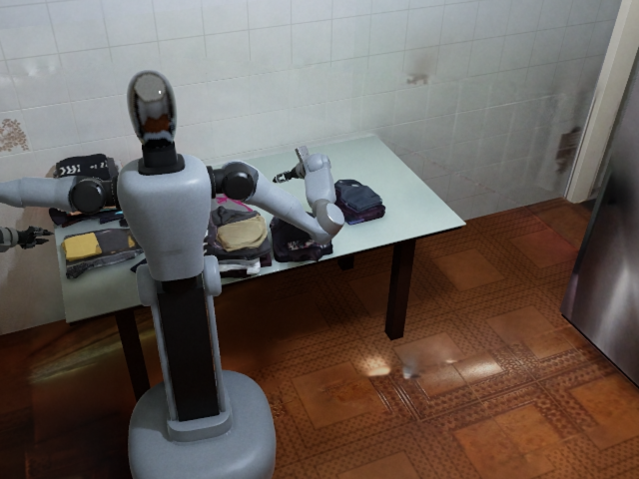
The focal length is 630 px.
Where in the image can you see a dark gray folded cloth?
[116, 239]

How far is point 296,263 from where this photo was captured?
246.6 cm

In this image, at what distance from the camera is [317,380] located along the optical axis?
294.5 centimetres

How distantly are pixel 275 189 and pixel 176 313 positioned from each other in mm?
551

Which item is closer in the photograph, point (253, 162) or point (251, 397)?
point (251, 397)

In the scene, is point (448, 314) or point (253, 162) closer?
point (253, 162)

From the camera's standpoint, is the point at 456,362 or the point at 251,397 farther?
the point at 456,362

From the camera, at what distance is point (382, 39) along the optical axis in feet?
9.985

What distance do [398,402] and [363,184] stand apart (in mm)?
1017

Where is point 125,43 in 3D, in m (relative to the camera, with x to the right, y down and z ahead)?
(-0.805, -0.813, 2.582)

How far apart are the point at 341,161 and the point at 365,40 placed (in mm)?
586

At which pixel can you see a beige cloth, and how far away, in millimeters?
(245,231), 2425 millimeters

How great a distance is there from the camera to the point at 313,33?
9.459 ft

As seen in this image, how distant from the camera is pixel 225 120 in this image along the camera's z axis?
2959mm

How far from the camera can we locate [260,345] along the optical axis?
311.7 centimetres

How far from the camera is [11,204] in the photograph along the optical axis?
1.805 metres

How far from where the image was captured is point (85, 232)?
2615 millimetres

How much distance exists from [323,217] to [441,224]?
817 millimetres

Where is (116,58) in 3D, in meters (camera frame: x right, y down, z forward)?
(-0.849, -0.757, 2.602)
